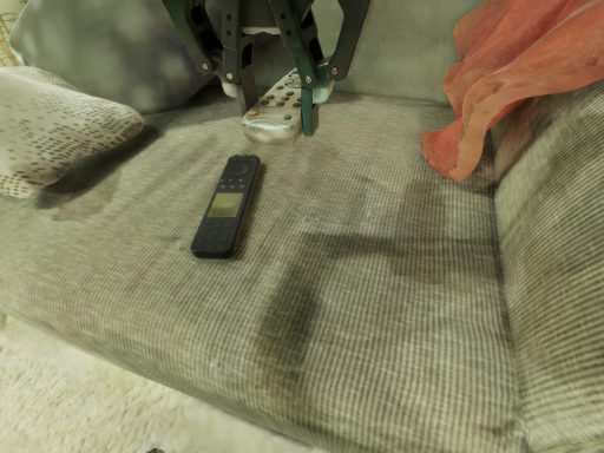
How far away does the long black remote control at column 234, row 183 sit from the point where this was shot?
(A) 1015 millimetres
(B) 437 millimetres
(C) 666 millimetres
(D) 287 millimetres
B
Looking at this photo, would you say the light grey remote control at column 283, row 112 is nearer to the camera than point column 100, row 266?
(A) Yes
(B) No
A
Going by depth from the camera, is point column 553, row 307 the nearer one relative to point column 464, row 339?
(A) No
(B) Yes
B
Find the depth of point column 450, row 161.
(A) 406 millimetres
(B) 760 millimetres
A
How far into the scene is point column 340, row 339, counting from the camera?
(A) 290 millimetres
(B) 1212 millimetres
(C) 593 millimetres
A
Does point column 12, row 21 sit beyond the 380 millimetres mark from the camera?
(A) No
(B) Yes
B
